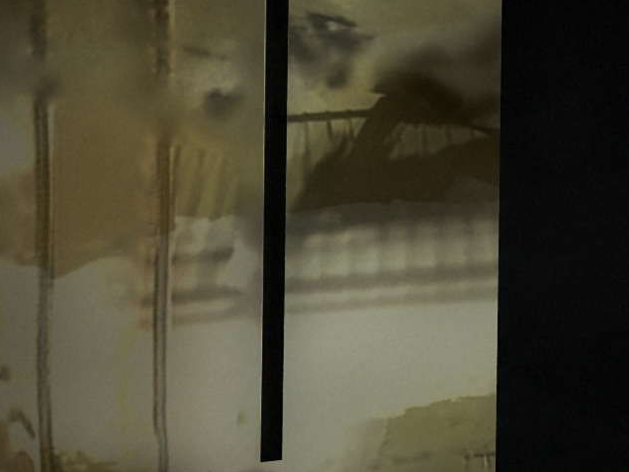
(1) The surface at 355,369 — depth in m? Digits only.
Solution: 3.3
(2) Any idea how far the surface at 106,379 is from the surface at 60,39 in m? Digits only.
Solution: 0.4
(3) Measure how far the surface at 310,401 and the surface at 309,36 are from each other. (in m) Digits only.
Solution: 0.4
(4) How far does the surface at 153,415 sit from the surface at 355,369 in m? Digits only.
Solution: 0.2
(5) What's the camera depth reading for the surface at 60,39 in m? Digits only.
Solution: 3.1
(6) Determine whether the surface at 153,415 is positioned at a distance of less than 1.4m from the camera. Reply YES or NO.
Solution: NO
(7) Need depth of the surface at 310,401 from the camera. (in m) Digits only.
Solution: 3.3
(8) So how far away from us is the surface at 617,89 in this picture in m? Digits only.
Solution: 2.9
